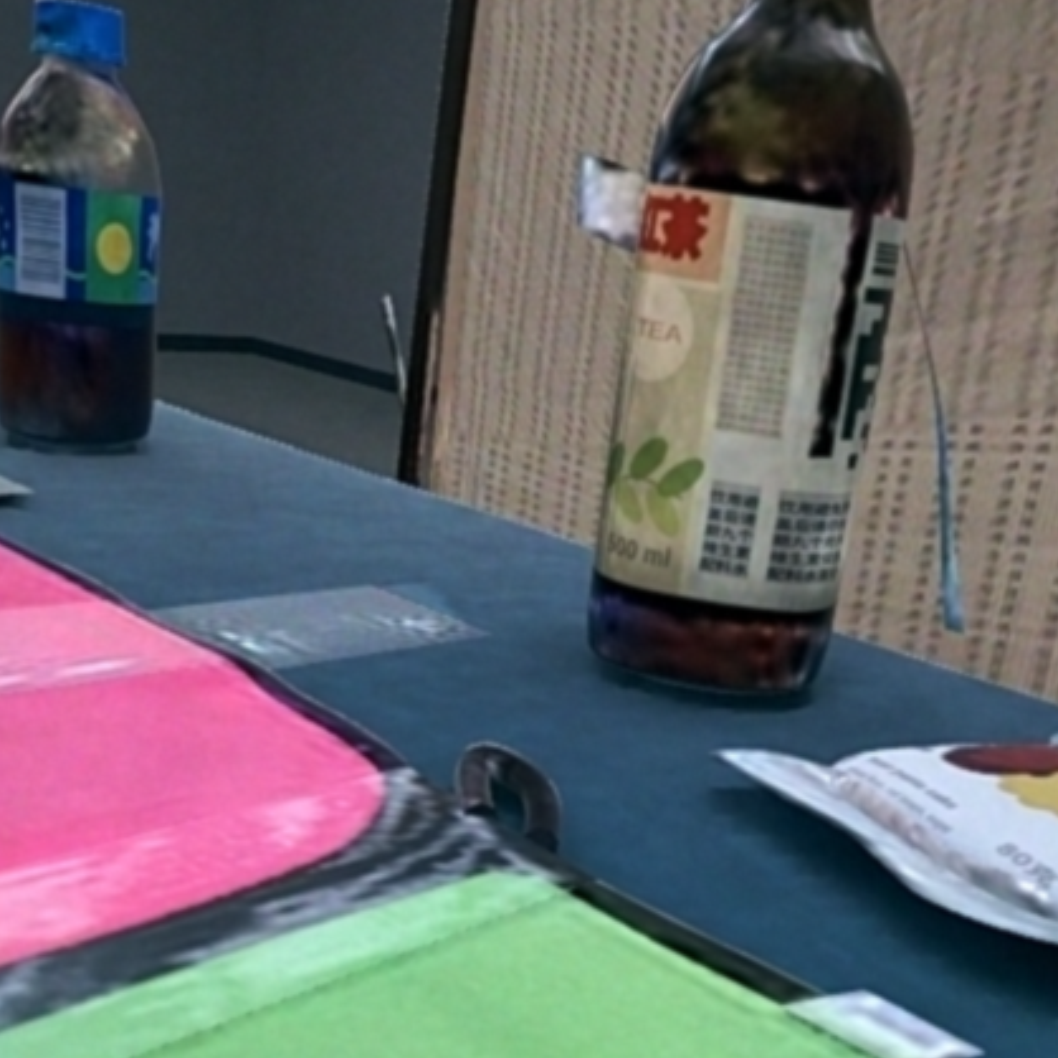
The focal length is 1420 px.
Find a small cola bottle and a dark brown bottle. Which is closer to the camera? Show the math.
Small cola bottle: pixel (51, 175), depth ≈ 51.2 cm
Dark brown bottle: pixel (687, 517), depth ≈ 34.7 cm
Compare the depths: 34.7 < 51.2
Closer to the camera: dark brown bottle
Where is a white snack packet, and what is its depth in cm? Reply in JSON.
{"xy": [1054, 841], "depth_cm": 25.2}
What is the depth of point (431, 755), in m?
0.304
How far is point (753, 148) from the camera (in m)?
0.323
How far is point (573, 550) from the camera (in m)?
0.507
